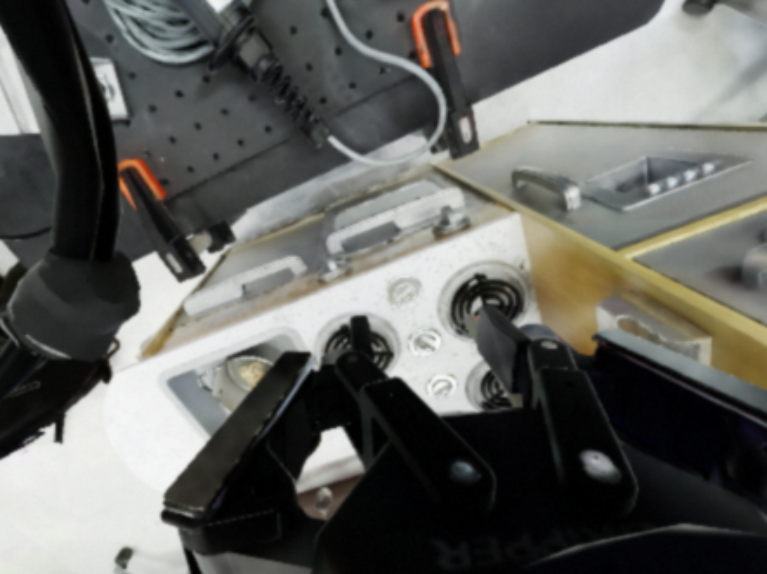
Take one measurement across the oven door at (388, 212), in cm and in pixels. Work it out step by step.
Physical size ≈ 30.0 cm
Endpoints: (321, 240), (461, 184)
Size in pixels = sqrt((461 - 321)^2 + (240 - 184)^2) = 151 px
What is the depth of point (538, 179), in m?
0.499
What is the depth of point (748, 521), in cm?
6.4
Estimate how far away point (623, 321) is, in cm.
34.3
